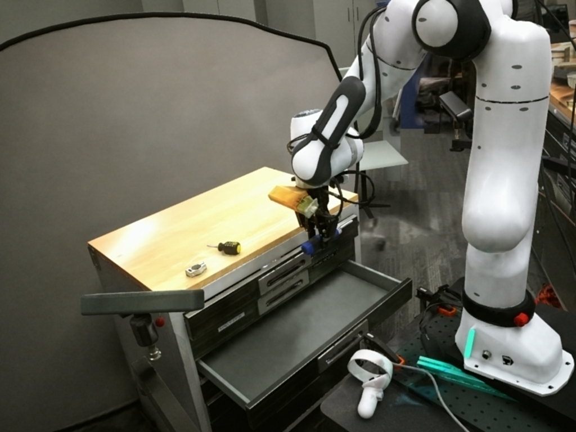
**In this picture, how far from the camera is the white vr controller at (373, 395), in meters? A rough figure will do. Just the number.**
1.0

**In this picture, how far from the camera is the yellow black screwdriver at (232, 250), in meters? A rough figure will do. Just the number.**
1.3

**In this picture, how far from the camera is the spot at pixel (281, 154), in meters? A rough figure will do. Just the number.**
2.2

**In this picture, how far from the camera is the spot at pixel (53, 33), in meters? A rough figure will do. Just the number.**
1.6

